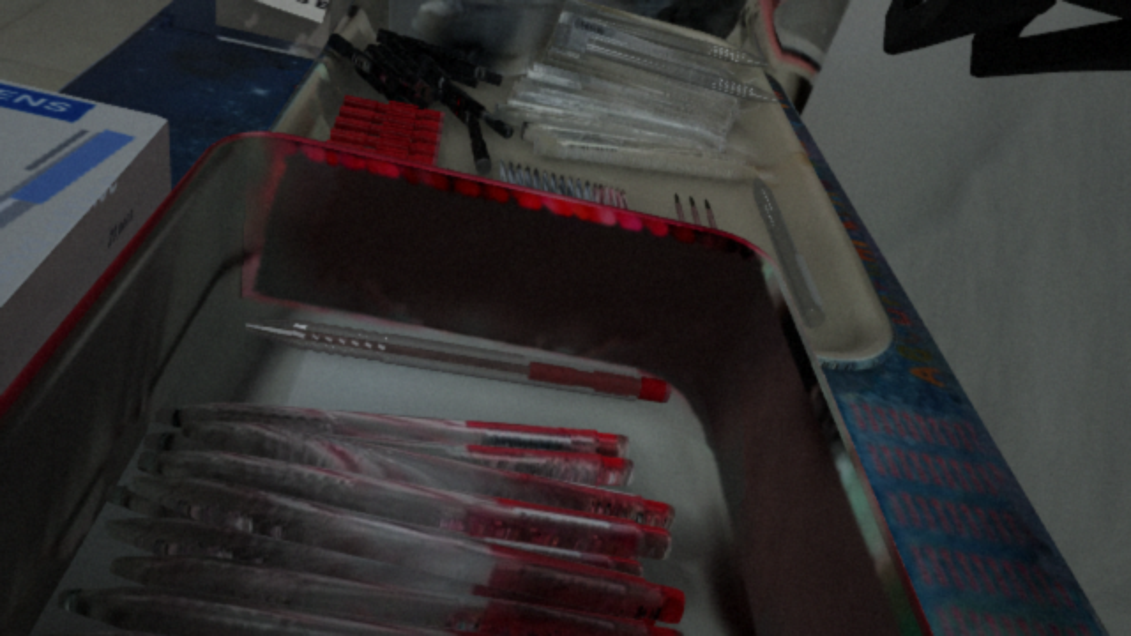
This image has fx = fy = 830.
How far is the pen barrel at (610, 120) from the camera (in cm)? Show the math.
Physical size ≈ 12.6 cm
Edge pixels: (507, 98), (726, 146)
Size in the image = √((726 − 507)² + (146 − 98)²) = 224 px
Depth = focal length × physical size ÷ size in the image = 830 × 12.6 ÷ 224 = 46.7 cm
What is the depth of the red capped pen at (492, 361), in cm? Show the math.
Physical size ≈ 13.7 cm
Edge pixels: (246, 324), (671, 389)
Size in the image = √((671 − 246)² + (389 − 324)²) = 430 px
Depth = focal length × physical size ÷ size in the image = 830 × 13.7 ÷ 430 = 26.4 cm
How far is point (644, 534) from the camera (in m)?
0.214
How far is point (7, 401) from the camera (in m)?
0.146
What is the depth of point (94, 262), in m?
0.188
